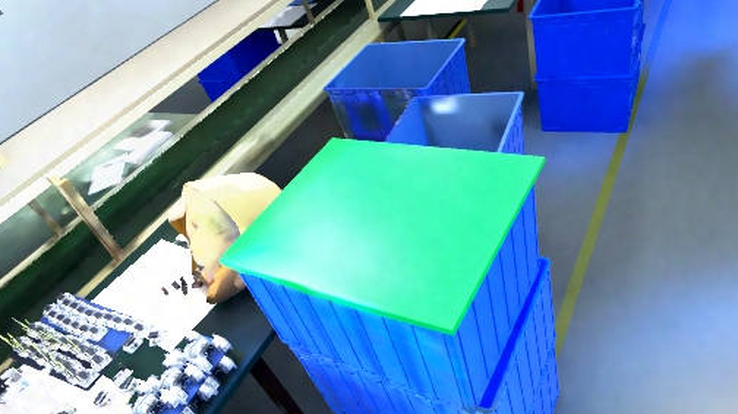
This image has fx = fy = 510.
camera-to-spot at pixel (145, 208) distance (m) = 2.1
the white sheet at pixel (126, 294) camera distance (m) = 1.7
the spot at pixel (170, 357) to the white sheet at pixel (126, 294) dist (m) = 0.5
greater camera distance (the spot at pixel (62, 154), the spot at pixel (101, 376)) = spot at pixel (62, 154)
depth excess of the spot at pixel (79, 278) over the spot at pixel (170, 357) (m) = 0.6
